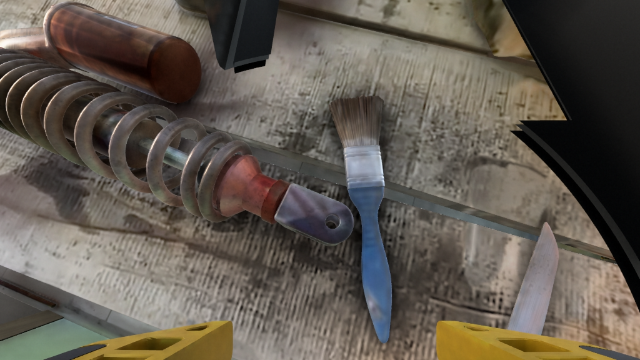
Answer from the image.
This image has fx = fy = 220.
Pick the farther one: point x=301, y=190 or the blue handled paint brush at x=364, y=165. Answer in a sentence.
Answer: Comparing point x=301, y=190 with the blue handled paint brush at x=364, y=165, the object at greater depth is the blue handled paint brush at x=364, y=165.
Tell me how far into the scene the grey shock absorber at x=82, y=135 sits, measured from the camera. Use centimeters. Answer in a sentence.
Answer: From the viewpoint of this photo, the grey shock absorber at x=82, y=135 is 13.1 cm away.
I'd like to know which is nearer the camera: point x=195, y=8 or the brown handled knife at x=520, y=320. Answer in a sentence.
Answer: Of point x=195, y=8 and the brown handled knife at x=520, y=320, the lower depth value goes to the brown handled knife at x=520, y=320.
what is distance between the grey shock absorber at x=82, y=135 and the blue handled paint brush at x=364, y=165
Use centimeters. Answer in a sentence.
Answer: Going straight from the grey shock absorber at x=82, y=135 to the blue handled paint brush at x=364, y=165 covers 17.6 cm.
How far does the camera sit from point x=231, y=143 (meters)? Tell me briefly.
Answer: The distance from the camera to point x=231, y=143 is 0.135 m.
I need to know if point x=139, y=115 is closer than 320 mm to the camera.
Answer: yes
